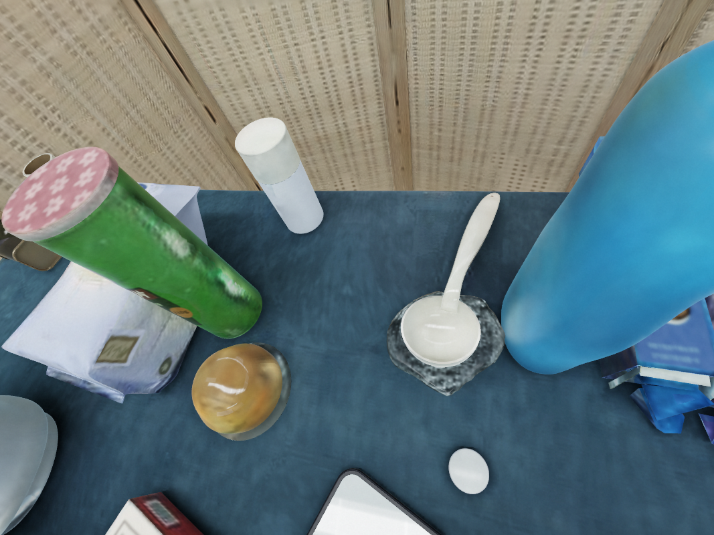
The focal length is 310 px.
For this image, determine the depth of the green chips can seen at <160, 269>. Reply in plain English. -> Estimated at 231 millimeters.
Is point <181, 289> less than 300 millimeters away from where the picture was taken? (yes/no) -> yes
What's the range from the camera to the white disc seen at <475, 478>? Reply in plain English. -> About 234 millimeters from the camera.
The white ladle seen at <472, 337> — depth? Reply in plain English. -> Depth: 276 millimeters.
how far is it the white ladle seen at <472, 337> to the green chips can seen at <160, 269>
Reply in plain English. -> About 262 millimeters apart.
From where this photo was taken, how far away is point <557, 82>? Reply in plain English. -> The camera is 644 millimeters from point <557, 82>.
